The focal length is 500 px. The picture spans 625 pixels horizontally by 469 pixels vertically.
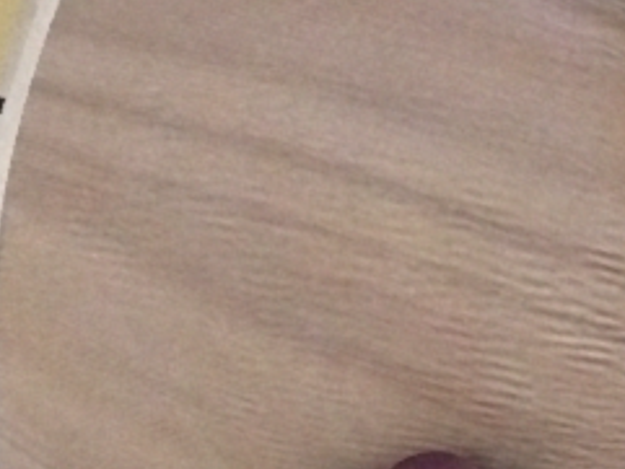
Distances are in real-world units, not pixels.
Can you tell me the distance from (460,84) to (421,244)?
2.13 inches

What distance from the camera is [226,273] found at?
0.573ft

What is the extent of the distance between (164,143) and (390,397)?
121mm

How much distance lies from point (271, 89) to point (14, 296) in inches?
5.71

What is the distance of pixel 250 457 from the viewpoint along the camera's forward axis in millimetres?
178

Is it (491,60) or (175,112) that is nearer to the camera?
(491,60)

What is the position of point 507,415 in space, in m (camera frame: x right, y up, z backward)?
(0.066, -0.062, -0.154)

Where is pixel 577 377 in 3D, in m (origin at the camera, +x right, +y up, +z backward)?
(0.089, -0.047, -0.147)

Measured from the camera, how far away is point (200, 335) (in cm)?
17.9

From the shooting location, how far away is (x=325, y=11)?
16.2 cm

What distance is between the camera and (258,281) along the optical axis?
0.565 ft

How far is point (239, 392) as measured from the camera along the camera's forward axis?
17.7 cm

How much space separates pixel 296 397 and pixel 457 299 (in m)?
0.07

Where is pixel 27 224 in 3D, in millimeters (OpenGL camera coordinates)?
(-125, 9, -197)

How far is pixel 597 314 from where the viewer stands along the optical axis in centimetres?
14.5

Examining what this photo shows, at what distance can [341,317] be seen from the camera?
16.6 centimetres

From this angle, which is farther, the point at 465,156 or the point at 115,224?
the point at 115,224

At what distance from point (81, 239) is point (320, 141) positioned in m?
0.10

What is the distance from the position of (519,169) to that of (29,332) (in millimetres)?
210

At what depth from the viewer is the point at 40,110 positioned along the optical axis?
0.633 ft

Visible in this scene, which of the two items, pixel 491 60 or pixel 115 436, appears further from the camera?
pixel 115 436
